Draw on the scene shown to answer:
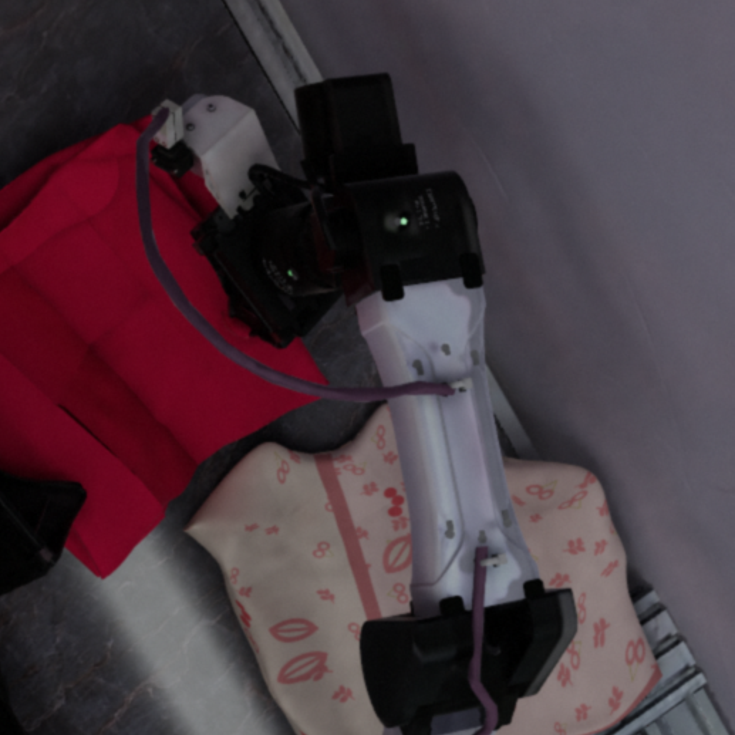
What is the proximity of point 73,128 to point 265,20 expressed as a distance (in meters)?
0.183

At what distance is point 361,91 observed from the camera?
1.004m

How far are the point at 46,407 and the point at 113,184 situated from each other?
6.15 inches

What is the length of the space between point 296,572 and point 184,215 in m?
0.283

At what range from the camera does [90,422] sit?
3.845 ft

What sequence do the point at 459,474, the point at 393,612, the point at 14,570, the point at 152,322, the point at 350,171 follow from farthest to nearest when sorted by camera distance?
the point at 393,612
the point at 152,322
the point at 14,570
the point at 350,171
the point at 459,474

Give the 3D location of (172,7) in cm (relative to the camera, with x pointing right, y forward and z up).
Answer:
(-14.2, 127.1, 26.2)

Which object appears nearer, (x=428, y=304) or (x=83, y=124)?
(x=428, y=304)

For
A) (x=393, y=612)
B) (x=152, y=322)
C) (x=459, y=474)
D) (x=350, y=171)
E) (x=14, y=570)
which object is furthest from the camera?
(x=393, y=612)

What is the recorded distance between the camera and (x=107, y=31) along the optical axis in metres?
1.257

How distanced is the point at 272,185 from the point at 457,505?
0.930 ft

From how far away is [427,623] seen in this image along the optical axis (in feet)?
3.002

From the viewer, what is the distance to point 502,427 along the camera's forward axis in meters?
1.379

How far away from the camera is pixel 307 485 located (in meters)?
1.276

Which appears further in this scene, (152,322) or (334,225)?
(152,322)

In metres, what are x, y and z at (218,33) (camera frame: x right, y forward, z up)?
(-0.110, 1.281, 0.245)

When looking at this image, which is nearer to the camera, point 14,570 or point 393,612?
point 14,570

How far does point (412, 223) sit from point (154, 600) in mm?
440

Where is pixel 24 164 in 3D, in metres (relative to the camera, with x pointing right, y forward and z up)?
(-0.244, 1.240, 0.145)

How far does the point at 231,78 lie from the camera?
1.283 m

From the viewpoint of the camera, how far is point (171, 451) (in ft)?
4.071

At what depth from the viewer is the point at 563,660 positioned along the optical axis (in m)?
1.333

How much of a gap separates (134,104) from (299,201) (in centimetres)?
20.7
